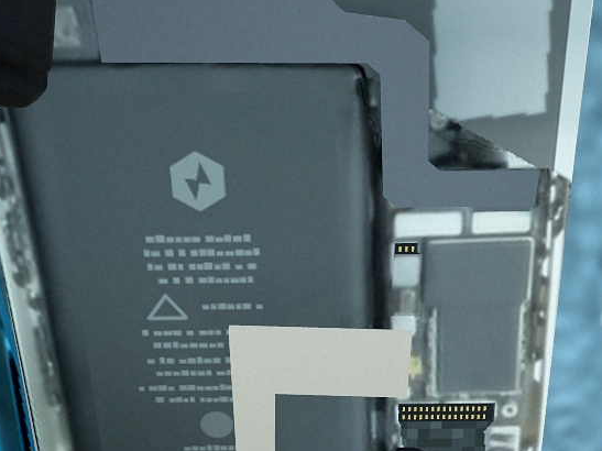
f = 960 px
[request] Next, the distance between the spot at pixel <463, 235> and the light grey angular plate at <251, 359>. Answer in centimeters.
[reply] 3.4
[request] Is the camera more than 22 cm away from the spot at pixel <463, 235>? Answer yes or no.
[reply] No
[request] If I'm looking through this camera, how far away is the light grey angular plate at <251, 359>? Answer in centimeters.
[reply] 10.2
[request] What's the depth of the spot at pixel <141, 31> in this frame? Answer in centimeters.
[reply] 10.5
[request] I want to know how far the spot at pixel <177, 233> is from the camera. Answer in centimeters.
[reply] 12.1
[request] Check if the spot at pixel <450, 331> is closer to camera than the spot at pixel <365, 47>. Answer yes or no.
[reply] No
